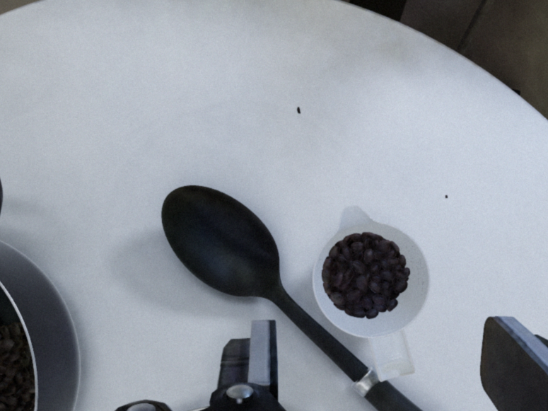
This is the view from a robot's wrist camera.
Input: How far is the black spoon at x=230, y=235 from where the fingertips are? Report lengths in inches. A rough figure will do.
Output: Distance is 14 in.
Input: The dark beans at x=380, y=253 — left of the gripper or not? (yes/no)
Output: no
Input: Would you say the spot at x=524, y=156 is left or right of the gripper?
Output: Right, judging by the image.
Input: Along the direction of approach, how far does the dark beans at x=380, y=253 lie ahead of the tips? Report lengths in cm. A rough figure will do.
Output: 30 cm in the pointing direction.
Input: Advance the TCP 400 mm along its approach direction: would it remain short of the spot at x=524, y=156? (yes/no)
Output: no
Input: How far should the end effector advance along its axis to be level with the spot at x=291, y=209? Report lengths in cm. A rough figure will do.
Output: Still 34 cm.
